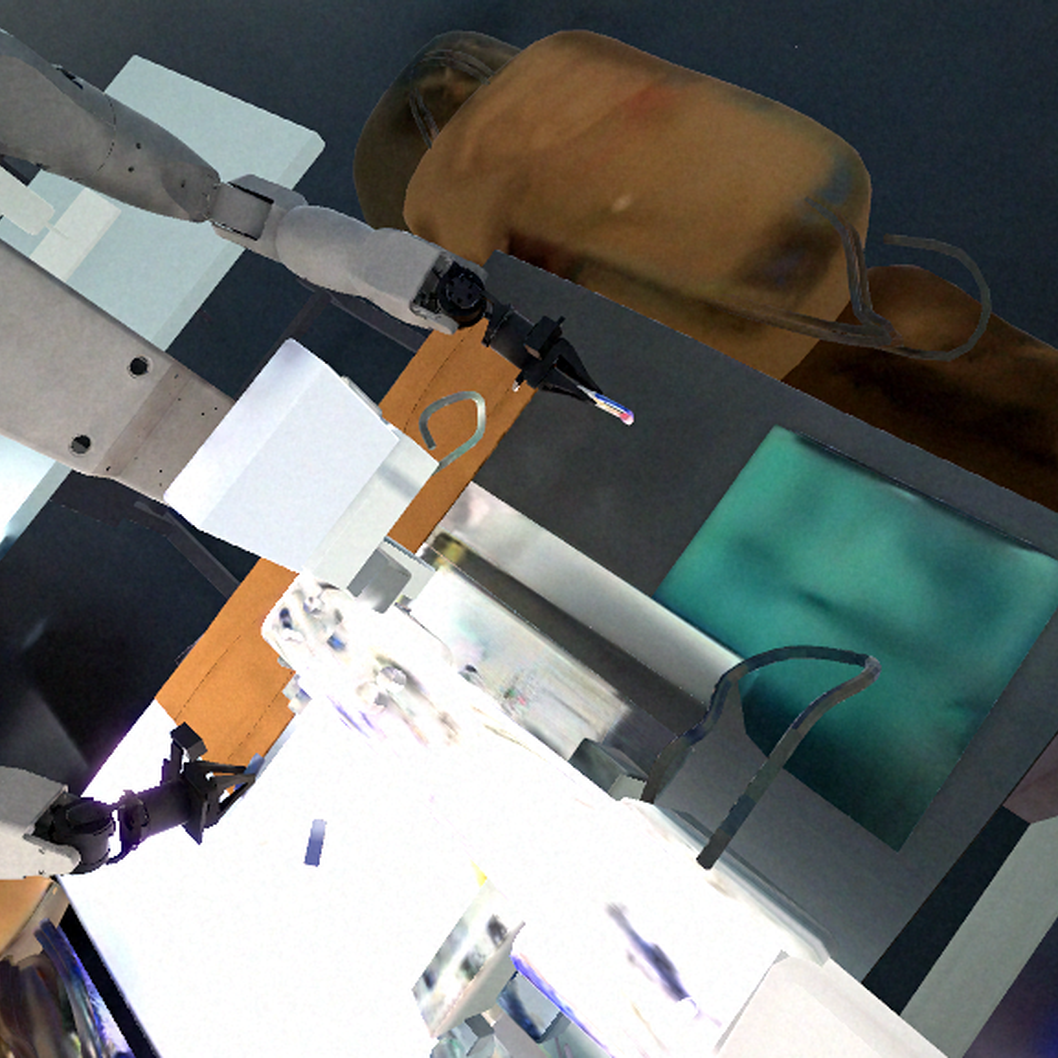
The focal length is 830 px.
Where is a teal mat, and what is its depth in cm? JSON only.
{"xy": [913, 564], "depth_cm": 94.8}
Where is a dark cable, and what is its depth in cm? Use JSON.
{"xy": [719, 693], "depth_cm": 84.1}
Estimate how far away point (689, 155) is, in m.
1.484
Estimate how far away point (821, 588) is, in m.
0.978
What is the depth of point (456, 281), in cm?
103.7
